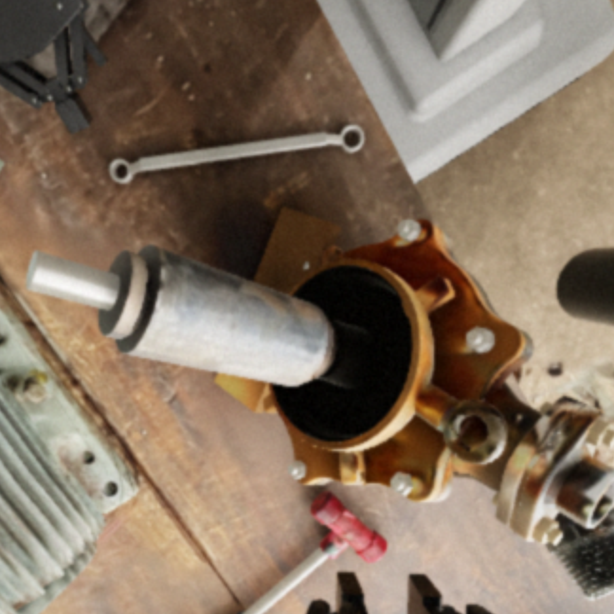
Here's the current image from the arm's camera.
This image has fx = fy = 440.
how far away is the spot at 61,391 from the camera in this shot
The estimated depth of the spot at 61,391 from the camera is 41.6 centimeters.
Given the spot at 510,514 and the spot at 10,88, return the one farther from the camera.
Comparing the spot at 510,514 with the spot at 10,88, the object at greater depth is the spot at 10,88.
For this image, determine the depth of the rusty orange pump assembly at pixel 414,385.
The rusty orange pump assembly at pixel 414,385 lies at roughly 24.7 centimeters from the camera.
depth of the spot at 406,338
The spot at 406,338 has a depth from the camera of 29.1 centimeters.
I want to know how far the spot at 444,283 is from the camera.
The spot at 444,283 appears at a camera distance of 27.0 centimeters.
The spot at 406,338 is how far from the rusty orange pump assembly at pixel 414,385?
The rusty orange pump assembly at pixel 414,385 and the spot at 406,338 are 4.9 centimeters apart.
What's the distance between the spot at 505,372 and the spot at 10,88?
The spot at 10,88 lies at a distance from the spot at 505,372 of about 35.6 centimeters.
